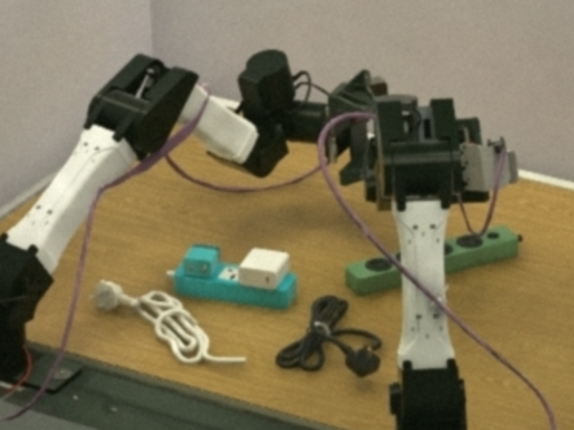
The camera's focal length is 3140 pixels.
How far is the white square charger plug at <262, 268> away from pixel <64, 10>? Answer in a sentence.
The direct distance between the white square charger plug at <262, 268> and pixel <64, 10> works out to 2.0 feet.
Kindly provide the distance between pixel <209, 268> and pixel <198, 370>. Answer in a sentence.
The Euclidean distance from pixel <209, 268> to pixel <198, 370> measures 0.6 feet.
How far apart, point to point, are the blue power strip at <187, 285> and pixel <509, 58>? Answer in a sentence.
distance from the blue power strip at <187, 285> to pixel <509, 58> is roughly 2.0 feet
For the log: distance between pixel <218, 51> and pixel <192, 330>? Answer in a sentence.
The Euclidean distance from pixel <218, 51> to pixel <192, 330> measures 2.4 feet.
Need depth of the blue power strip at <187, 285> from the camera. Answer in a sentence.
In this image, the depth of the blue power strip at <187, 285> is roughly 13.4 feet.
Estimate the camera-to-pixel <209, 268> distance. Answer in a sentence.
The camera sees pixel <209, 268> at a depth of 13.4 feet.
